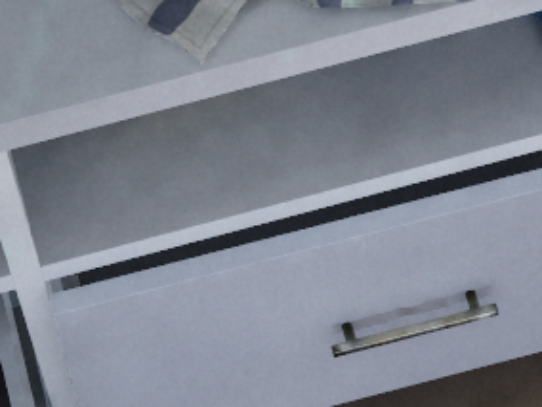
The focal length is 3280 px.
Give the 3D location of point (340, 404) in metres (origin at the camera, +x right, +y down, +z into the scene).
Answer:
(0.057, 0.163, 2.679)

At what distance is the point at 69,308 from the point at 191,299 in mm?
91

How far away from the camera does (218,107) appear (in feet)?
7.79

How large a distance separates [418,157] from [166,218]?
18.5 cm

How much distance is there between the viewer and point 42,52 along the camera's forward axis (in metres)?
2.17

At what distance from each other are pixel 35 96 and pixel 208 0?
0.13 meters

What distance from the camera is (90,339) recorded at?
2377 millimetres

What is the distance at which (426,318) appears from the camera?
2482 millimetres

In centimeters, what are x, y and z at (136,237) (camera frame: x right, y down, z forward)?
(-9.5, 2.4, 232.8)

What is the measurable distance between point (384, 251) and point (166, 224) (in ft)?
0.54

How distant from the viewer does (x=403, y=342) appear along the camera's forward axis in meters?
2.51

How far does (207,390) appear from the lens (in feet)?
8.18

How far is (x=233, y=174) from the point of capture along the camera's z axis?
2.35 metres

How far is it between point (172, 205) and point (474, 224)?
8.67 inches

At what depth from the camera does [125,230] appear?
91.78 inches

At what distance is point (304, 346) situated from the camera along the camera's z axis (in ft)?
8.11

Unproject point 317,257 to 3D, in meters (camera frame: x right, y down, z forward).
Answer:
(0.034, 0.038, 2.357)
